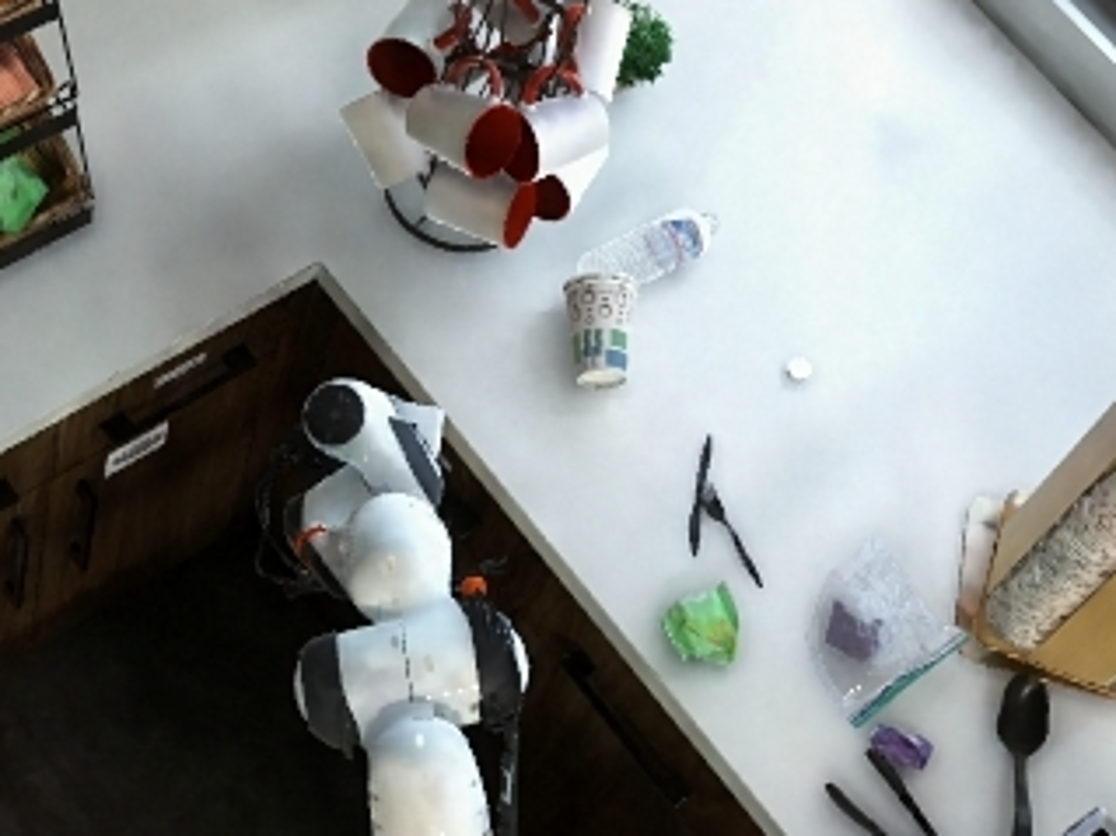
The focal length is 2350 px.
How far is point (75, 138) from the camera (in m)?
2.94
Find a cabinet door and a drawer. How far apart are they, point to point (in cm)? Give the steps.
Cabinet door: pixel (103, 526), depth ≈ 319.1 cm
Drawer: pixel (229, 344), depth ≈ 294.3 cm
Difference across the image ≈ 29.0 cm
Depth difference = 319.1 - 294.3 = 24.8 cm
Total distance = √(difference across the image² + depth difference²) = √(29.0² + 24.8²) = 38.2 cm
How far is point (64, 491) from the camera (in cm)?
299.8
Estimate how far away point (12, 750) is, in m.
3.47
